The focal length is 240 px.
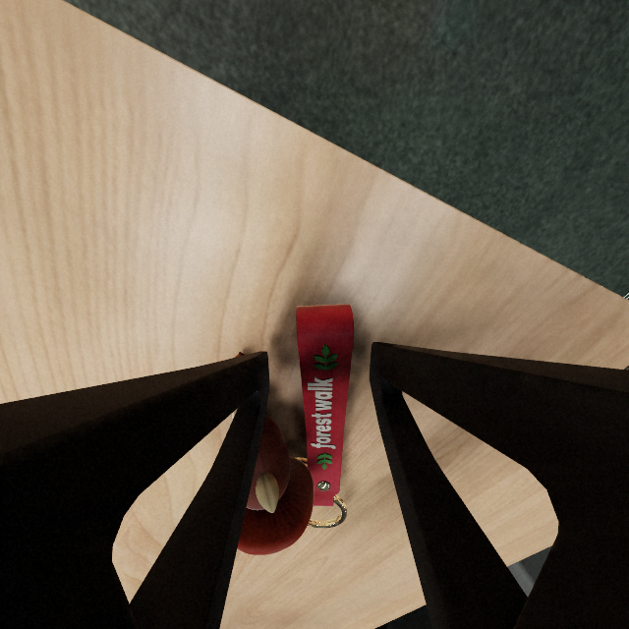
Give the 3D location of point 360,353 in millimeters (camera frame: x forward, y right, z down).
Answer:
(88, 17, 14)

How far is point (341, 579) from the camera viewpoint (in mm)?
197

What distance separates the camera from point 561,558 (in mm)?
21

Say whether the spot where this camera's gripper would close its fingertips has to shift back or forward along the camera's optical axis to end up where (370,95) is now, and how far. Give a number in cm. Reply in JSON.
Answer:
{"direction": "forward", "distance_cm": 46.3}

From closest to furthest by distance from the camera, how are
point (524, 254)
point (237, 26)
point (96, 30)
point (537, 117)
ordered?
point (96, 30) → point (524, 254) → point (237, 26) → point (537, 117)

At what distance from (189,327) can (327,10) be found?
0.738m

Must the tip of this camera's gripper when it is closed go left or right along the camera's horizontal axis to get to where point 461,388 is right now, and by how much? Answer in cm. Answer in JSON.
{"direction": "right", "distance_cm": 1.9}

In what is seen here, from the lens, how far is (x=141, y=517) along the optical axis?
14.7cm

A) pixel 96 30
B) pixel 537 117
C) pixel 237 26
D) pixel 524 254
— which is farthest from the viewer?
pixel 537 117

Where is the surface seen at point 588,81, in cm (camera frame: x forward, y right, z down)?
(53.6, 60.7, -51.8)

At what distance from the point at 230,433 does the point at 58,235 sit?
0.073 m

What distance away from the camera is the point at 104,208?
0.212 ft

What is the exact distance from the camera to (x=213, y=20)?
49.1 centimetres

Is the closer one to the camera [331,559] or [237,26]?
[331,559]

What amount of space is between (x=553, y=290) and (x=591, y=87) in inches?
34.42

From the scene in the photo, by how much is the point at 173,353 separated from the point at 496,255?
4.34 inches

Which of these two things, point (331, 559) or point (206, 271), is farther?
point (331, 559)

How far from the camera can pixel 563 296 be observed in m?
0.077

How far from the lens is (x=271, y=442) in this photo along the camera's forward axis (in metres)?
0.084

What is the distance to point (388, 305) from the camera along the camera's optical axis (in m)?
0.078

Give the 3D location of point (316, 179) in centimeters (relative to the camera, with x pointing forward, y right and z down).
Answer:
(6.1, 0.1, -3.4)

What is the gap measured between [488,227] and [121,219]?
0.331 ft

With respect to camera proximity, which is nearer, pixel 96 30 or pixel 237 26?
pixel 96 30

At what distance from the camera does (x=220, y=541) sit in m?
0.047

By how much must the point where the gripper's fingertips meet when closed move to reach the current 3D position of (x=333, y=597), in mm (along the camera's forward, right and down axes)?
(136, 16, 239)

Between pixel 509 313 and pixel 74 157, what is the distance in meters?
0.130

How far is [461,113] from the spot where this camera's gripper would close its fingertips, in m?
0.761
